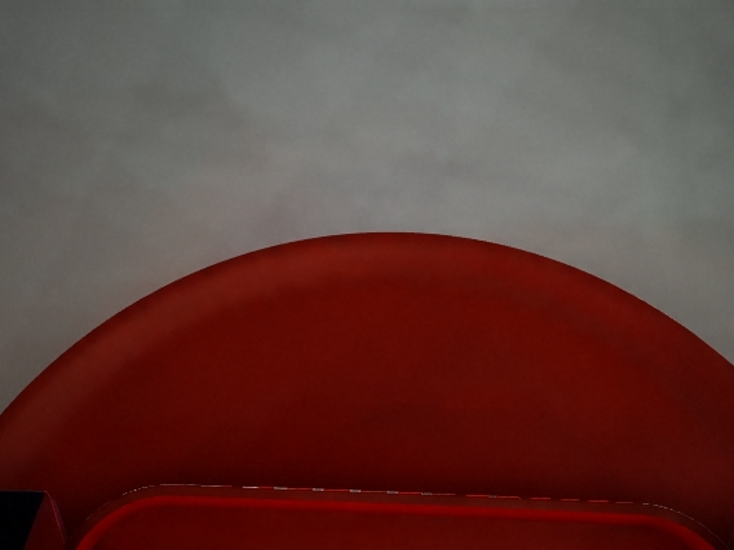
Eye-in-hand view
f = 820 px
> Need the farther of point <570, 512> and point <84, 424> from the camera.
point <84, 424>
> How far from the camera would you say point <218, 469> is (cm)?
10.9
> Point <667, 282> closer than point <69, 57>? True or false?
true
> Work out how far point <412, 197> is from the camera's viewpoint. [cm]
21.8
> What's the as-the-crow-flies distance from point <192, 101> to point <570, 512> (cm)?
18.0
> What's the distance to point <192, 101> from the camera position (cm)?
23.6
